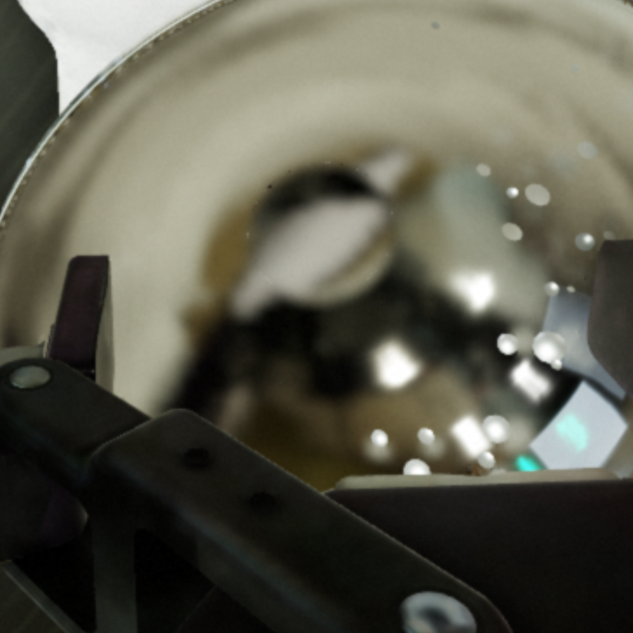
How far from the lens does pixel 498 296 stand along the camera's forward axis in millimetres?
191

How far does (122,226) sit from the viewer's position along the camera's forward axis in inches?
6.53

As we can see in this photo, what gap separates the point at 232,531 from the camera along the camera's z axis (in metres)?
0.08

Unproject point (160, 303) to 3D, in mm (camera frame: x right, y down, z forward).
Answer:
(-31, -3, 180)

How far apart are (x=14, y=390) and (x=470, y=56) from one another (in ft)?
0.32

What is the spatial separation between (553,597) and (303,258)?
4.43 inches

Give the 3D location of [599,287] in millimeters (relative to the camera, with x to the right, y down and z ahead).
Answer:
(48, -6, 166)

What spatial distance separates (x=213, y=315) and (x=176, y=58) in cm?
6.3

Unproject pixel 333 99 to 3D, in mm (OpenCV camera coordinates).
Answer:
(3, -41, 171)

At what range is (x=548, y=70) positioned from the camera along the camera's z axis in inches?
6.11

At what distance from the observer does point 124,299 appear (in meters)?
0.17

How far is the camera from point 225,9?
13.1 cm

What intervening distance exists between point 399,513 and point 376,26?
0.294 feet

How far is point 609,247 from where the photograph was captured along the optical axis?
0.16m

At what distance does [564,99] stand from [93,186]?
82 millimetres

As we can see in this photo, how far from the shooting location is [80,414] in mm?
101

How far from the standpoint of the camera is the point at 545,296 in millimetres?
186
